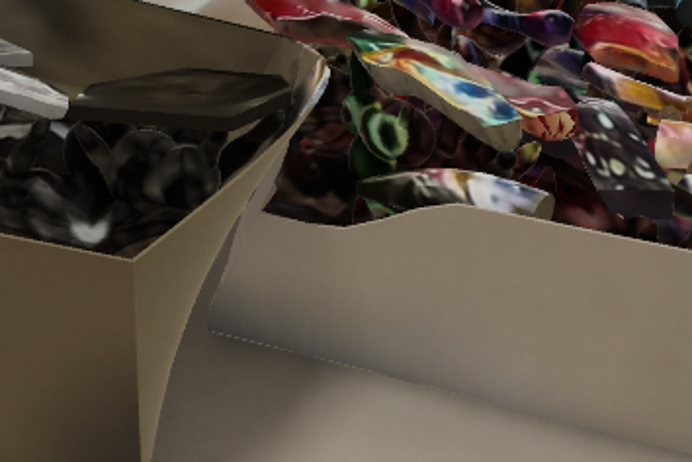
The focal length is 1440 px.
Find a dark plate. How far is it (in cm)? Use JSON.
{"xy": [223, 92], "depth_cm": 59.8}
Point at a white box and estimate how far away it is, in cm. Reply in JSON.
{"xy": [472, 308], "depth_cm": 57.7}
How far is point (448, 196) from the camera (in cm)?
56.9
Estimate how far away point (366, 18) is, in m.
0.641
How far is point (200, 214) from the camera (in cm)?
51.1
